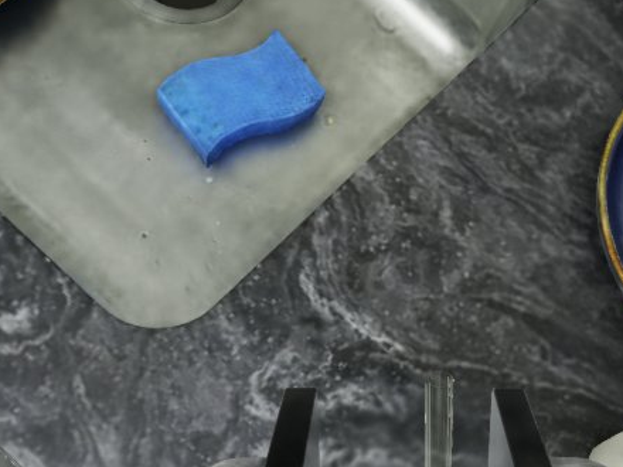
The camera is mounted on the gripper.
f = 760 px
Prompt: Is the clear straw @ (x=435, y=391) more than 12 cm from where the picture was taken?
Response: yes

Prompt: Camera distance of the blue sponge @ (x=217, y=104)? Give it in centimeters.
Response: 61.8 cm

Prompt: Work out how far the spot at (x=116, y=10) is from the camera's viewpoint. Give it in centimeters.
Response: 66.8 cm

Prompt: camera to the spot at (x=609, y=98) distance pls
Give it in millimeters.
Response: 516 mm

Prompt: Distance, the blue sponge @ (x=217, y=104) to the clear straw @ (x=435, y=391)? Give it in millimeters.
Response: 407 mm

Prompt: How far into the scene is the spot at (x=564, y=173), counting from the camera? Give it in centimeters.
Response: 49.1 cm

